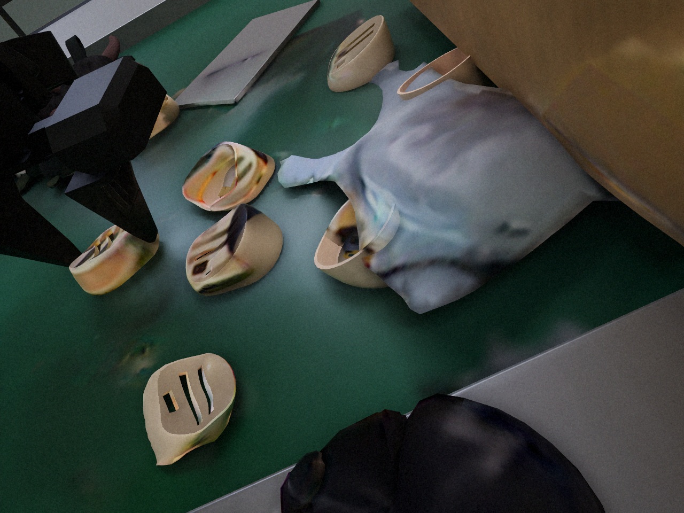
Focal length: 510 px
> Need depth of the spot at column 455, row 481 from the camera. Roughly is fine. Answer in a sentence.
Measured from the camera, the spot at column 455, row 481 is 12 centimetres away.
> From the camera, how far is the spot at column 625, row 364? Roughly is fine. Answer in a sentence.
The depth of the spot at column 625, row 364 is 16 centimetres.
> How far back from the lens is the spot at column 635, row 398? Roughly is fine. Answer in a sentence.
The spot at column 635, row 398 is at a depth of 15 centimetres.
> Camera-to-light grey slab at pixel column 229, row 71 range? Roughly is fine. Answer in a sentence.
From where the picture was taken, the light grey slab at pixel column 229, row 71 is about 48 centimetres away.
